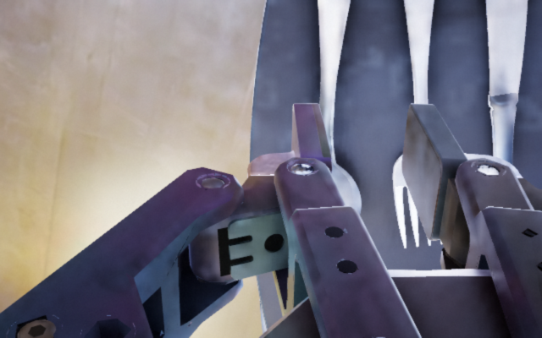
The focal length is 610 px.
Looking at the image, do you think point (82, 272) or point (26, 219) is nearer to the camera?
point (82, 272)

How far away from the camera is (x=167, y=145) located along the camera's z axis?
111.8 centimetres

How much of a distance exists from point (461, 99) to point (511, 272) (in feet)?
0.63

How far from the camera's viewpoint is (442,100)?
27.3cm

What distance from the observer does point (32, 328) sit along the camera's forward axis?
8.4 cm

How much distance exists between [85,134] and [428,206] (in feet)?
3.39

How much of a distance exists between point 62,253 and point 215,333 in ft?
1.24

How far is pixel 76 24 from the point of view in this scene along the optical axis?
1000 millimetres

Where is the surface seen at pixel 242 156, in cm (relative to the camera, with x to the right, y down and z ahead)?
(-5.2, -2.3, 113.0)

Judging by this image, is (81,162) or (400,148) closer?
(400,148)

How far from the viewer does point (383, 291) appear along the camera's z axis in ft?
0.28

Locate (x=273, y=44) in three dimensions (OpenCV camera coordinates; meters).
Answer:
(0.001, -0.053, 0.259)

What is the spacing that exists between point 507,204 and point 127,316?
7.3 centimetres

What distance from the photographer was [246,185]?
132 millimetres

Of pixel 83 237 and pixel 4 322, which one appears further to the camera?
pixel 83 237

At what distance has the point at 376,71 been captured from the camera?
0.871 ft

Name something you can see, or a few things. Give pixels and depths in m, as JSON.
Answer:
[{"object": "metal cutlery", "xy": [416, 28], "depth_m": 0.249}]

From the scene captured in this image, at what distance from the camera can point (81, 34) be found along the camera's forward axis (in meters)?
1.01
